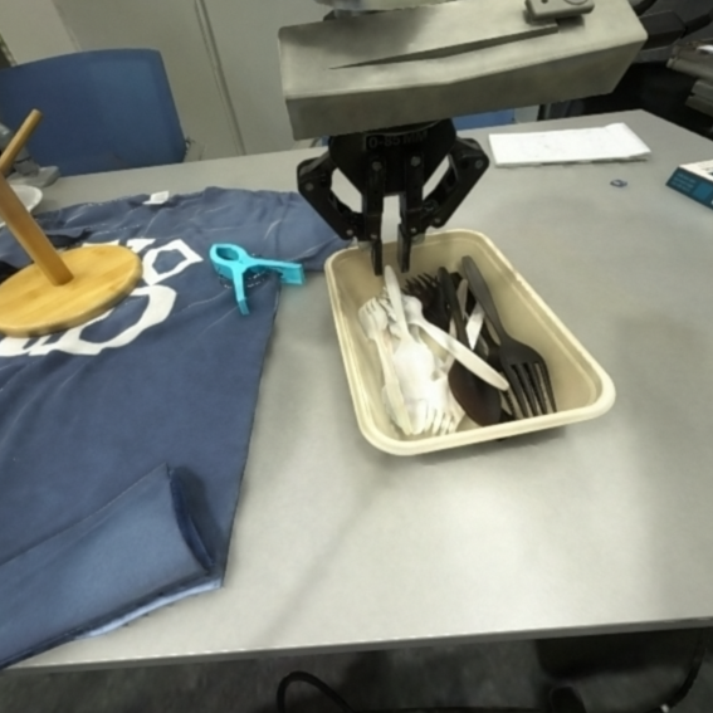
Prompt: What distance separates pixel 45,380 from the turquoise peg at 224,268 (inches)? No need to be exact.
Response: About 8 inches, straight-line.

Prompt: Which lies at the greater depth: the white napkin at 611,150 or the wooden stand at 9,309?
Response: The white napkin sits farther back.

Prompt: Which is at less depth: the white plastic spoon at 406,365 or the turquoise peg at 224,268?
Response: The white plastic spoon is nearer the lens.

Prompt: From the camera, how far is the white plastic fork at 410,315 (inches)? No need to be exact.
Response: Somewhere near 13 inches.

Prompt: distance from camera to the black plastic fork at 435,297 (inches)? No need to be exact.
Response: The camera is 13 inches from the black plastic fork at 435,297.

Prompt: between pixel 135,416 and pixel 322,125 which is further from camera
Response: Pixel 135,416.

